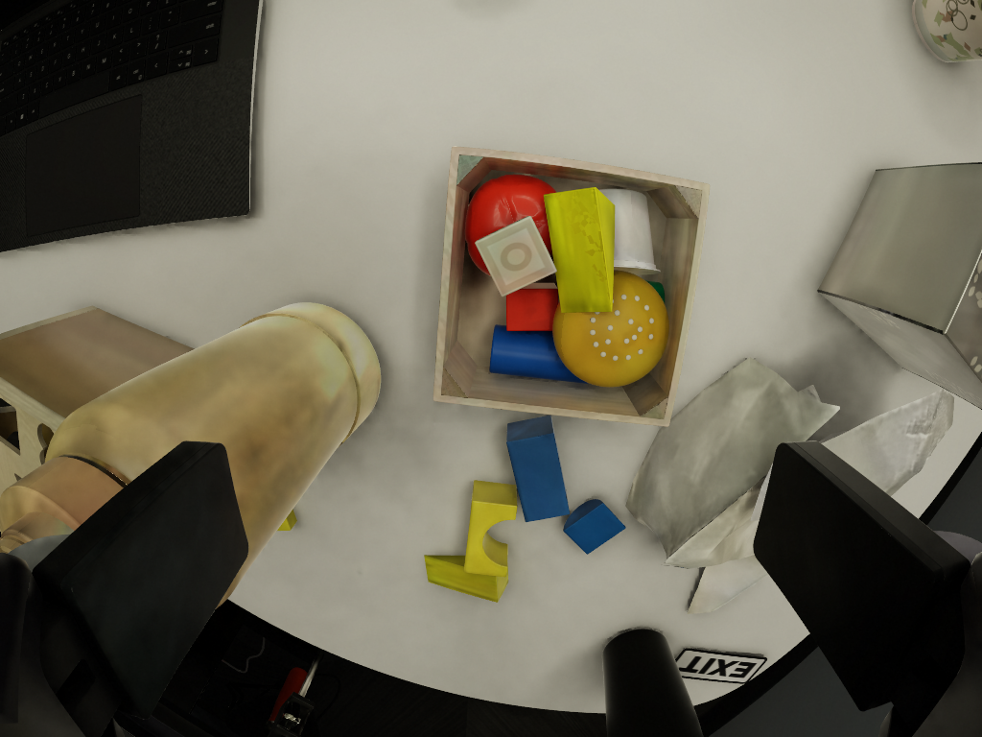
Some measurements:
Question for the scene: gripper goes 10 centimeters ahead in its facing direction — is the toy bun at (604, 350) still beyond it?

Yes.

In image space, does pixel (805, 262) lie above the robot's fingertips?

Yes.

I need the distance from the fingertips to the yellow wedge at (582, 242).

18.1 centimeters.

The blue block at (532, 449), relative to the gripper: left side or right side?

Right.

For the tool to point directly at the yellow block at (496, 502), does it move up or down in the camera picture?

Down.

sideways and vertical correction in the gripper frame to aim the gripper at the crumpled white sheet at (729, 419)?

14.9 centimeters to the right and 7.1 centimeters down.

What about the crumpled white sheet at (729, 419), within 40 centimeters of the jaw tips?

Yes.

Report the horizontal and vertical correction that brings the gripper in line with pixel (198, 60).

19.9 centimeters to the left and 17.0 centimeters up.

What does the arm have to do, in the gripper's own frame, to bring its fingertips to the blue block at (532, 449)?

2.3 centimeters to the right, 9.0 centimeters down and 20.3 centimeters forward.

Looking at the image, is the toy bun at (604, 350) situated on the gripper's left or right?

Right.

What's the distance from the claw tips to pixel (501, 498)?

25.0 centimeters.

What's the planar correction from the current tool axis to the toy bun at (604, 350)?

5.7 centimeters to the right and 2.1 centimeters down.

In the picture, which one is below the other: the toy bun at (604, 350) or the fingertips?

The fingertips.

